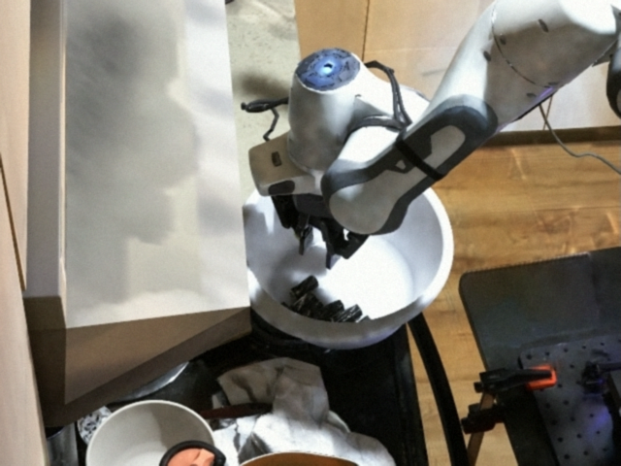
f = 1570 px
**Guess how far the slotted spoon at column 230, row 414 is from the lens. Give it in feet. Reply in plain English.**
Measured from the camera, the slotted spoon at column 230, row 414 is 6.3 feet away.

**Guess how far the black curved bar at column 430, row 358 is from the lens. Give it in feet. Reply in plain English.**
Measured from the camera, the black curved bar at column 430, row 358 is 6.9 feet away.

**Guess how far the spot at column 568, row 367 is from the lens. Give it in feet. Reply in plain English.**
Measured from the camera, the spot at column 568, row 367 is 6.7 feet away.

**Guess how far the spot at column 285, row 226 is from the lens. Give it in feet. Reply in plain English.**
Measured from the camera, the spot at column 285, row 226 is 6.5 feet away.

